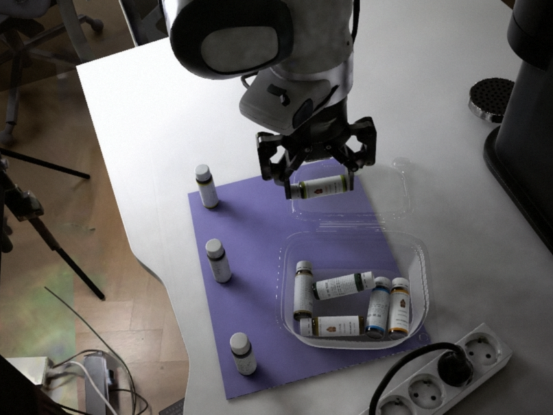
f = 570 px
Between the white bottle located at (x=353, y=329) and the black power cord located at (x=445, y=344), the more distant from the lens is the white bottle.
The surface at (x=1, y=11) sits 69.2 inches from the camera.
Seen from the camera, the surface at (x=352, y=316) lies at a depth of 27.7 inches.
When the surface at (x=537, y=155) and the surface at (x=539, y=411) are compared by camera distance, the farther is the surface at (x=537, y=155).
